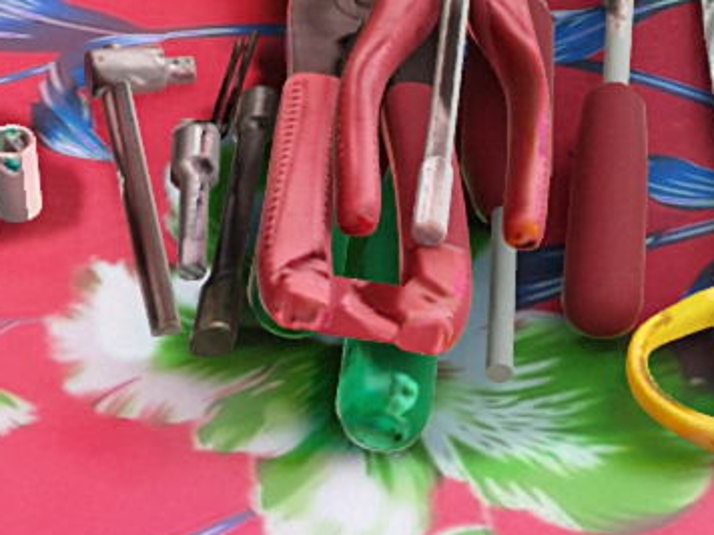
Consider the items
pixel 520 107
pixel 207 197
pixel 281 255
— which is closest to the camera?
pixel 281 255

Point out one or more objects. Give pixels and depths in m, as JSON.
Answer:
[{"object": "red handled cutters", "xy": [528, 127], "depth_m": 0.568}, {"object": "dark metal rod", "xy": [227, 261], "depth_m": 0.590}]

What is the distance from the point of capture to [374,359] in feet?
1.780

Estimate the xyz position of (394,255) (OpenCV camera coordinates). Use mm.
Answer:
(9, -3, 571)

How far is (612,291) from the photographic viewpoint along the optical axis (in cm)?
56.5

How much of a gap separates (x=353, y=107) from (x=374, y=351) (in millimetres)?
64

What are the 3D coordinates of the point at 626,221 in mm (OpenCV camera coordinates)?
(68, -12, 580)

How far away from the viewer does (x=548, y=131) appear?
57.0 cm

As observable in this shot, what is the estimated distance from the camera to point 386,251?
1.879 feet

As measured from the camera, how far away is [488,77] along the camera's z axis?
2.033ft

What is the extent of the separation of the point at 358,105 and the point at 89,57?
106 mm

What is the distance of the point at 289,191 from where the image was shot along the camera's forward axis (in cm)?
55.1

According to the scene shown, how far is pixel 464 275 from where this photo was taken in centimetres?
53.9

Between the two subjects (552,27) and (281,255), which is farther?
(552,27)

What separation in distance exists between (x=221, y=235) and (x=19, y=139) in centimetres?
6.0

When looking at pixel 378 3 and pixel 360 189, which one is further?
pixel 378 3

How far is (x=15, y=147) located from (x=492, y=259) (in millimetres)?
132

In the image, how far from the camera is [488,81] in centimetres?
61.8
